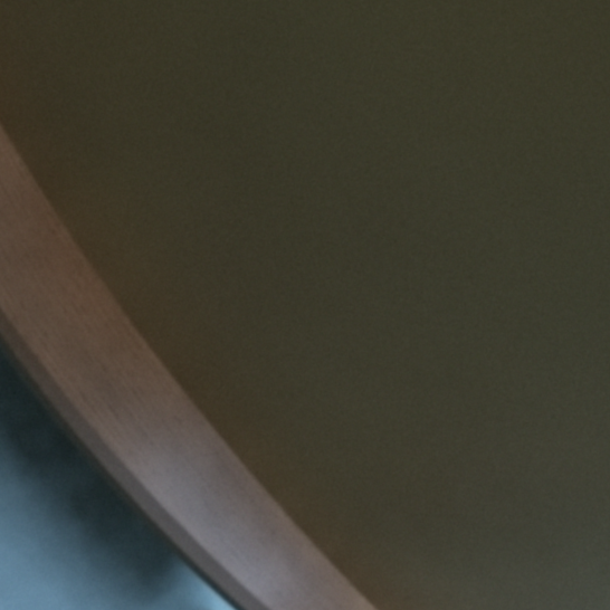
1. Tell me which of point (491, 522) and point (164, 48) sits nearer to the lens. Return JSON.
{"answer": "point (164, 48)"}
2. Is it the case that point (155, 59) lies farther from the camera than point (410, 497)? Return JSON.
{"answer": false}
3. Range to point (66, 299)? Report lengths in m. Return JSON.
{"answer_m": 0.315}
